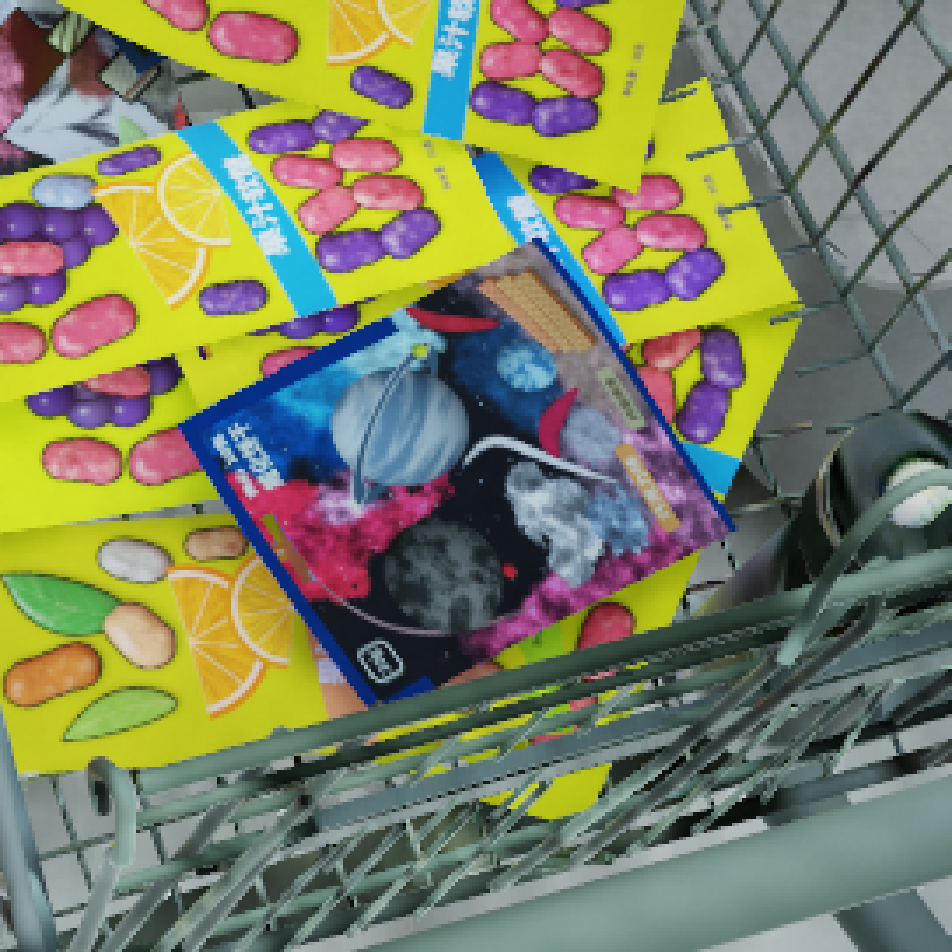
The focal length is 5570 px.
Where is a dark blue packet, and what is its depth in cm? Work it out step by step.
Location: (491, 460)
Opposite edges: (271, 573), (639, 380)
Size in pixels = √((639 - 271)² + (573 - 380)²) = 416 px
Actual size ≈ 15.8 cm
Depth = focal length × actual size / size in pixels = 5570 × 15.8 / 416 = 211.6 cm
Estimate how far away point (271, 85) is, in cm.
208.7
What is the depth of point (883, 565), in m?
1.55
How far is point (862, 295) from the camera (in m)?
2.35
